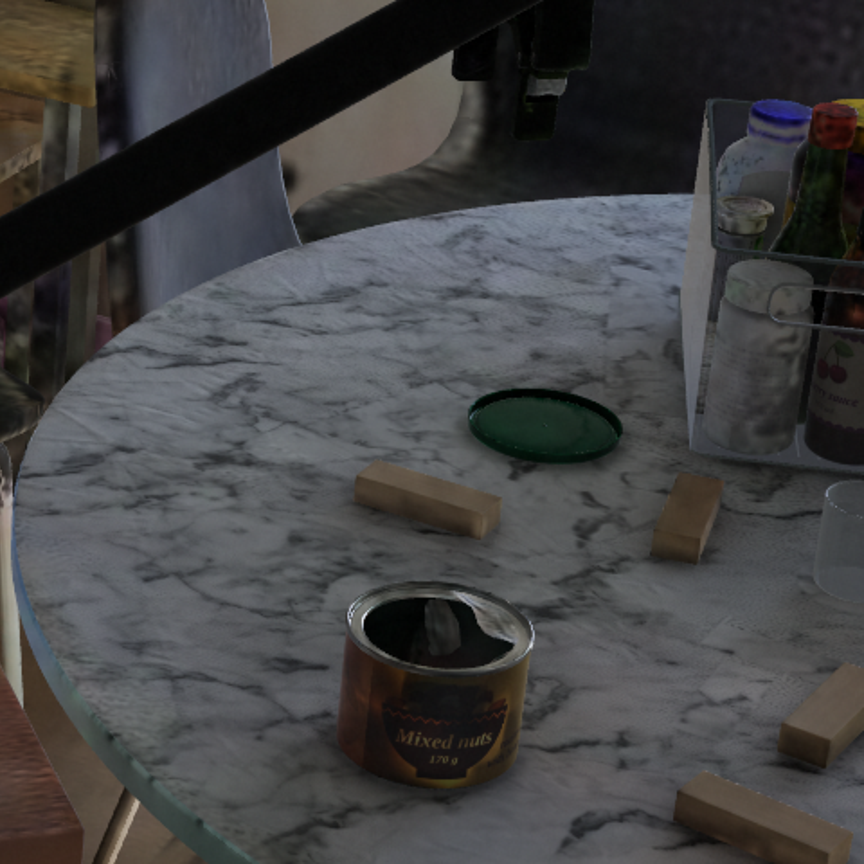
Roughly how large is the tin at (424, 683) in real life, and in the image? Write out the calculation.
Physical size: about 8.3 cm
Opposite edges: (342, 676), (525, 693)
Size in pixels = sqrt((525 - 342)^2 + (693 - 676)^2) = 184 px
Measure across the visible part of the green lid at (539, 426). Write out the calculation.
Physical size: about 9.0 cm
Opposite edges: (468, 426), (622, 426)
Size in pixels = 622 - 468 = 154 px
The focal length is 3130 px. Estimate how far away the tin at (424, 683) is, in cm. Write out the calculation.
Depth = focal length * physical size / size in pixels = 3130 * 8.3 / 184 = 141.2 cm
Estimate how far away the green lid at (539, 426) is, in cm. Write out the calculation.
Depth = focal length * physical size / size in pixels = 3130 * 9.0 / 154 = 182.9 cm
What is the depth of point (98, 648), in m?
1.504
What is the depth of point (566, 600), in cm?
157.8
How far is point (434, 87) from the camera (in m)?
3.203
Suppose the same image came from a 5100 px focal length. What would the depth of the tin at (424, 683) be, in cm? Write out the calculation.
Depth = focal length * physical size / size in pixels = 5100 * 8.3 / 184 = 230.1 cm
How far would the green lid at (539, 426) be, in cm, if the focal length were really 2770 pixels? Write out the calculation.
Depth = focal length * physical size / size in pixels = 2770 * 9.0 / 154 = 161.9 cm
